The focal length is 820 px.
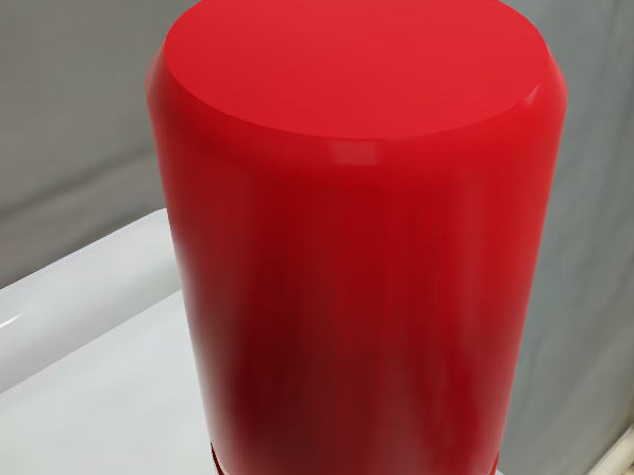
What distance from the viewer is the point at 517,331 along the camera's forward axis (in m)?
0.077

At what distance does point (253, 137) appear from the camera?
0.058 meters

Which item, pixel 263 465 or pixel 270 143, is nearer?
pixel 270 143

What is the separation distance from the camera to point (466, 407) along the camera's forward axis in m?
0.076

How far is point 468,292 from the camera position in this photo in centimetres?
6.6

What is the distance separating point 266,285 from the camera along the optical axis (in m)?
0.064

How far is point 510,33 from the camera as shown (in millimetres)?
69

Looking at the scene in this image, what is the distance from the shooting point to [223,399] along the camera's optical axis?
0.079m

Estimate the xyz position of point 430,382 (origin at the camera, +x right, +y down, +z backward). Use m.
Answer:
(0.010, 0.013, -0.070)

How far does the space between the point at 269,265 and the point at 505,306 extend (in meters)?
0.022

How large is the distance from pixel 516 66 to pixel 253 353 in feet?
0.106

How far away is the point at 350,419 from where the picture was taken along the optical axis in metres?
0.072

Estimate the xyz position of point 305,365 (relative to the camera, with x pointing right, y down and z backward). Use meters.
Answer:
(-0.001, 0.011, -0.069)

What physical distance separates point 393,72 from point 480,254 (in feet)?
0.051

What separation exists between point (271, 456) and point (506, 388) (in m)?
0.024

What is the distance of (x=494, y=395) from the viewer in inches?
3.10

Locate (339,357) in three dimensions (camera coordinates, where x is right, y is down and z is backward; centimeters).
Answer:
(0.2, 1.0, -6.7)
